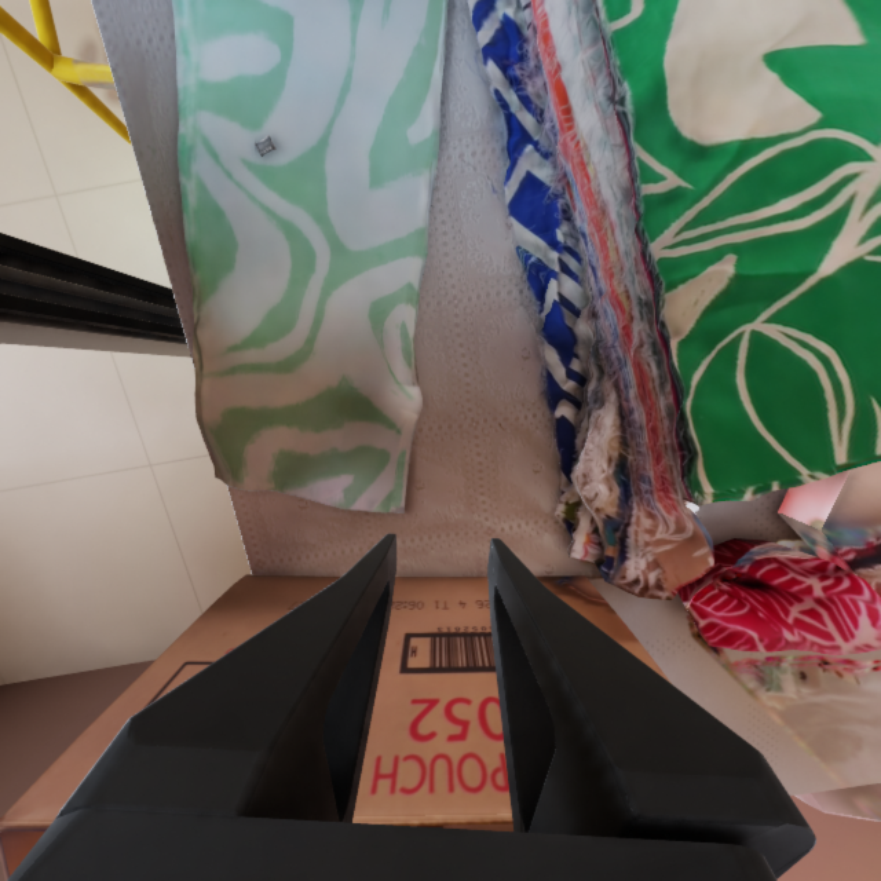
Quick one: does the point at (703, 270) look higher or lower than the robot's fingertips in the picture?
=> higher
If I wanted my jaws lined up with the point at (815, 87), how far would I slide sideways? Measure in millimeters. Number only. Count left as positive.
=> -202
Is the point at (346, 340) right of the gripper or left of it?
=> left
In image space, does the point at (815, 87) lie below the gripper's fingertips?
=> no
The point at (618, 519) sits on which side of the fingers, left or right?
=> right
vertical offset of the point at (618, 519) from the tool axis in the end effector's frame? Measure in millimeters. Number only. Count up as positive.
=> -111
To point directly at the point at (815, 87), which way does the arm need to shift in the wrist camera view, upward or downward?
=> up
